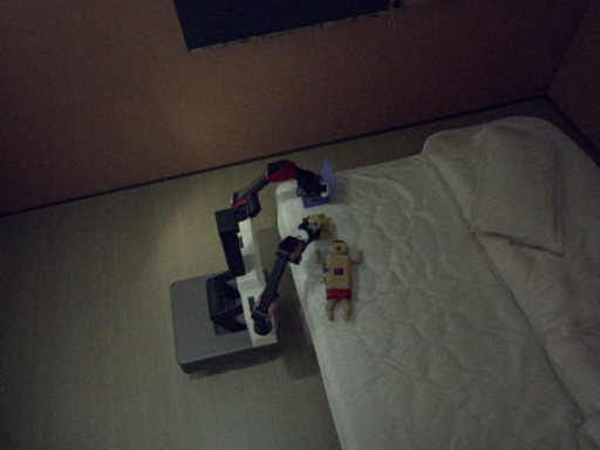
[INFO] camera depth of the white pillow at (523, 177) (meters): 2.79
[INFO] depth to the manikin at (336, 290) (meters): 2.60
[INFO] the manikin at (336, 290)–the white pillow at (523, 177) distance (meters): 1.16
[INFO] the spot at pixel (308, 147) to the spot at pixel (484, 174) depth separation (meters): 1.09
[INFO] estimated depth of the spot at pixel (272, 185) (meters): 3.85
